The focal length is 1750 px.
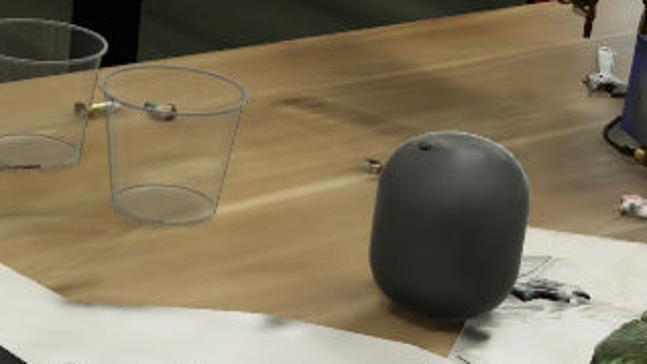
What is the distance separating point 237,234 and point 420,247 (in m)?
0.173

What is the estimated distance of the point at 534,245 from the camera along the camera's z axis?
119.6 cm

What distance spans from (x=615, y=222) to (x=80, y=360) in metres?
0.458

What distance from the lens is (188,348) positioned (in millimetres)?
994

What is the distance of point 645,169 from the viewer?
4.511 feet

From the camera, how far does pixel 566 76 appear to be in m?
1.587

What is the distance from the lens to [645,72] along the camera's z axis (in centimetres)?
141.7

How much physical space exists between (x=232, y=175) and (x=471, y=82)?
0.348 metres

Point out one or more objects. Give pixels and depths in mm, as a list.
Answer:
- round loudspeaker (424, 259): 1032 mm
- clear tub (149, 179): 1144 mm

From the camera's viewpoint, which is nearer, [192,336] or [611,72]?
[192,336]

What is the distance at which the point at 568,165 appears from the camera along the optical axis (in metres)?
1.363

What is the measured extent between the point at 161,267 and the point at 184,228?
0.215ft

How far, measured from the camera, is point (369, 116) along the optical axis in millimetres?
1416

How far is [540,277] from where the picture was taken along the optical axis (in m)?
1.145

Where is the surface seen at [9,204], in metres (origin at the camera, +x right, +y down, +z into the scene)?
(-0.207, 0.015, 1.165)

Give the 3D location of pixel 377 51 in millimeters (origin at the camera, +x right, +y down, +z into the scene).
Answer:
(49, -118, 1588)

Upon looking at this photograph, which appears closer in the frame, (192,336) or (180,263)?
(192,336)
